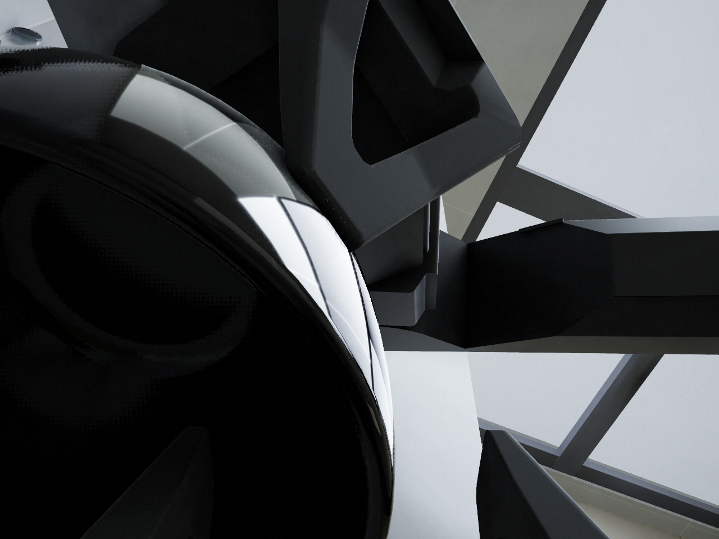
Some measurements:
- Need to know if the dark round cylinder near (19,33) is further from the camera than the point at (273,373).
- yes
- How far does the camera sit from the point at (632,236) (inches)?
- 19.0 in
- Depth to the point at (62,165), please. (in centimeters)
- 7.2 cm
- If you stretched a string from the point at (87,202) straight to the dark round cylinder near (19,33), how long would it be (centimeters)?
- 90.2 cm
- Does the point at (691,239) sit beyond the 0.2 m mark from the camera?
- yes
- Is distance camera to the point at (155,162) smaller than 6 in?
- yes
